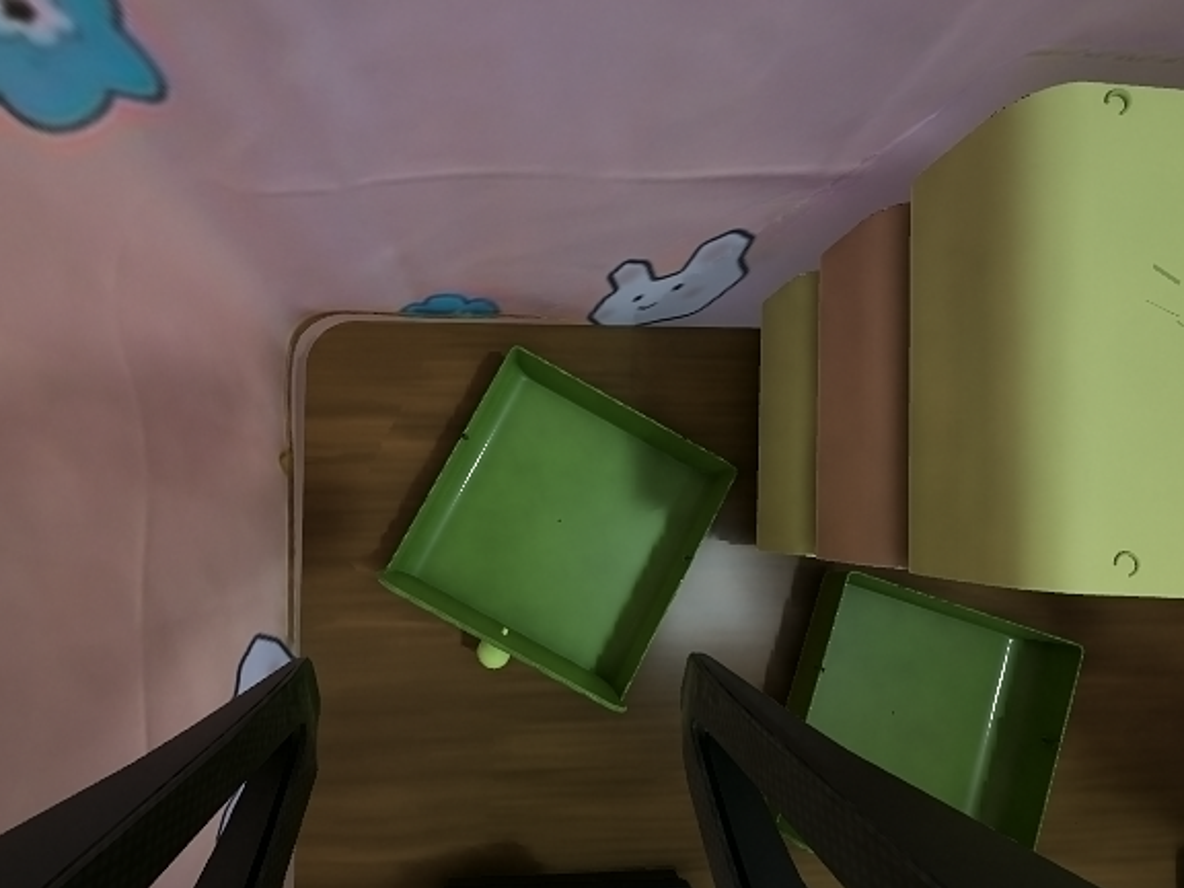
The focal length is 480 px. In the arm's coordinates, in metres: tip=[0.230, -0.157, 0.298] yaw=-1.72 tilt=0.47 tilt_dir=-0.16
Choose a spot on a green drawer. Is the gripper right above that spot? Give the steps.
Green drawer: at (597, 479)
Spot straight below the gripper: (501, 556)
Gap right in the picture: about 0.078 m
Gap up in the picture: about 0.062 m
Picture right, in the arm's axes = (cos(yaw), sin(yaw)) = (cos(-1.72), sin(-1.72)) = (-0.149, -0.989)
Picture up, in the arm's axes = (-sin(yaw), cos(yaw)) = (0.989, -0.149)
Move = gap right * picture right + gap up * picture up = 0.078 * (-0.149, -0.989) + 0.062 * (0.989, -0.149) = (0.050, -0.086) m
New position = tip + move = (0.230, -0.157) + (0.050, -0.086) = (0.280, -0.243) m
Length of the move = sqrt(0.050^2 + (-0.086)^2) = 0.099 m
Lined up (within 0.02 m)? 0.099 >= 0.02, so no
